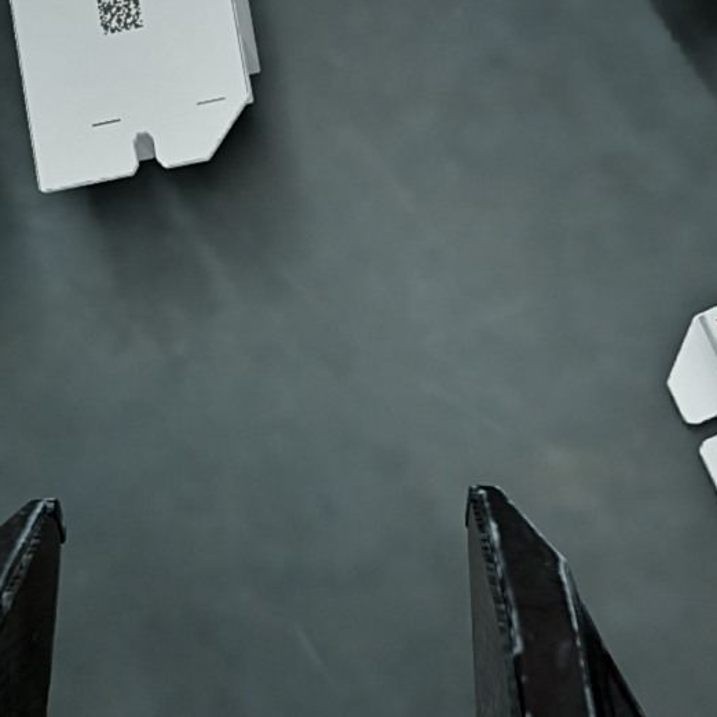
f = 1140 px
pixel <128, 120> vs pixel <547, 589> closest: Pixel <547, 589>
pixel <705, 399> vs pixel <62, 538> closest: Pixel <62, 538>
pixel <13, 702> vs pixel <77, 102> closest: Pixel <13, 702>
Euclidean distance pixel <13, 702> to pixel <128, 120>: 11.6 cm
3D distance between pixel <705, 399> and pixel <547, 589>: 10.9 cm
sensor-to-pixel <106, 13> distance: 20.4 cm
